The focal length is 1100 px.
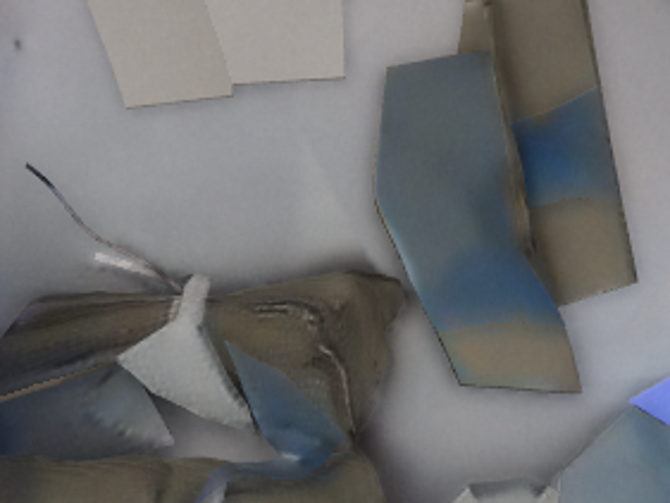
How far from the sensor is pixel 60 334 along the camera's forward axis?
0.59m

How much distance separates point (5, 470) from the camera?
0.52m

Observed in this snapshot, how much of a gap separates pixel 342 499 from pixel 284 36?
0.916ft

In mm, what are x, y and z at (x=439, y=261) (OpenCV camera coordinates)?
(58, 5, 626)

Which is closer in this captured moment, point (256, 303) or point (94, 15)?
point (256, 303)

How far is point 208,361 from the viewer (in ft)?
1.88

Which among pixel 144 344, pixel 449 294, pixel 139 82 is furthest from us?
pixel 139 82

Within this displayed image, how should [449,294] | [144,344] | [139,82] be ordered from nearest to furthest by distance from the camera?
[144,344]
[449,294]
[139,82]

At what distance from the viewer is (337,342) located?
59.5cm

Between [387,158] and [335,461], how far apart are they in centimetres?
17.7

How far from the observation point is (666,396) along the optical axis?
2.026 ft

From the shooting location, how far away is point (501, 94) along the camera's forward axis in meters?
0.65

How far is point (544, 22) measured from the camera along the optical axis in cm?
65.7

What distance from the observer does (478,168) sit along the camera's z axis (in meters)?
0.63

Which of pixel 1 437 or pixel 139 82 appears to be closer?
pixel 1 437

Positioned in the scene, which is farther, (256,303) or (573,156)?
(573,156)

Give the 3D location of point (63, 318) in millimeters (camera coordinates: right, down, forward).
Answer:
(-152, 37, 601)

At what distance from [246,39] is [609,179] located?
0.23 metres

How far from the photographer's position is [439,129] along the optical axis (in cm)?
63.9

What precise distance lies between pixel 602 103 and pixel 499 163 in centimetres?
7.0

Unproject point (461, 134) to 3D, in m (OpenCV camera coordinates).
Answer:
(0.071, -0.066, 0.638)

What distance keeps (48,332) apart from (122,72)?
172 millimetres

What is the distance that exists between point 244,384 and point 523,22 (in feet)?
0.89
